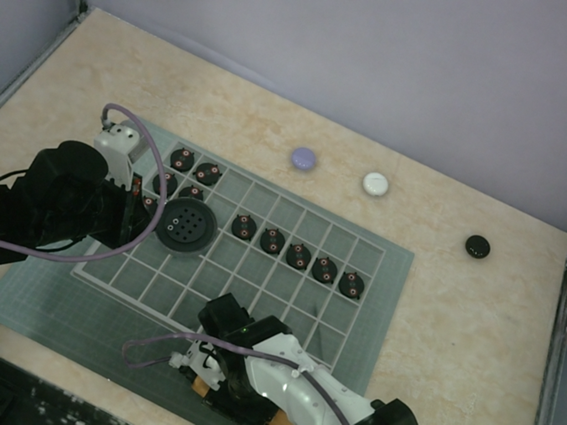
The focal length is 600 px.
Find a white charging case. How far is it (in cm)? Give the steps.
Position in the image: (375, 186)
Opposite edges: (363, 184), (388, 184)
Span in pixels = 388 - 363 = 25 px
Real span ≈ 5.0 cm
Distance from the camera = focal length * real span / span in pixels = 600 * 5.0 / 25 = 120.0 cm
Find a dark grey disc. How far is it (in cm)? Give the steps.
Position in the image: (268, 239)
Opposite edges: (271, 254), (273, 229)
Span in pixels = sqrt((273 - 271)^2 + (254 - 229)^2) = 25 px
Real span ≈ 4.7 cm
Distance from the camera = focal length * real span / span in pixels = 600 * 4.7 / 25 = 112.8 cm
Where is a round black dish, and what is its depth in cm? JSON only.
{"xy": [169, 250], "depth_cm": 101.5}
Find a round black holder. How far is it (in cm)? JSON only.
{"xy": [191, 215], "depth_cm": 105.5}
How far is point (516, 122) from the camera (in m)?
1.101
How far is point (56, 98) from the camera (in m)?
1.161
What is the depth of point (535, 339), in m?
1.111
